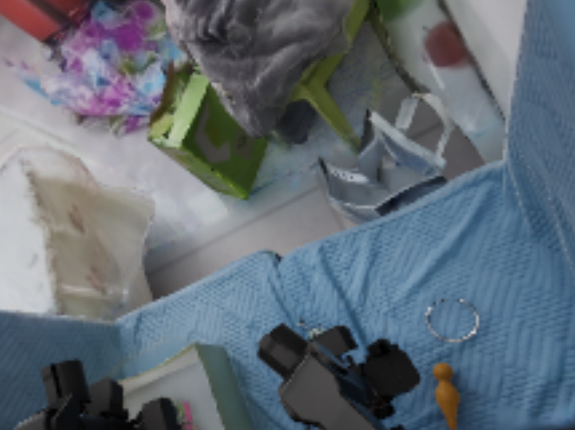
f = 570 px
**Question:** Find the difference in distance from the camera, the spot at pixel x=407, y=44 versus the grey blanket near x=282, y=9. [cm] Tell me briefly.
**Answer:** Just about 15cm.

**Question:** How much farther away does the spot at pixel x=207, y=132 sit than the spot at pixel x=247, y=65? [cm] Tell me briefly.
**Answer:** The spot at pixel x=207, y=132 is farther by 26cm.

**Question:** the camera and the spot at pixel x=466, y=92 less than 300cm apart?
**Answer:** Yes.

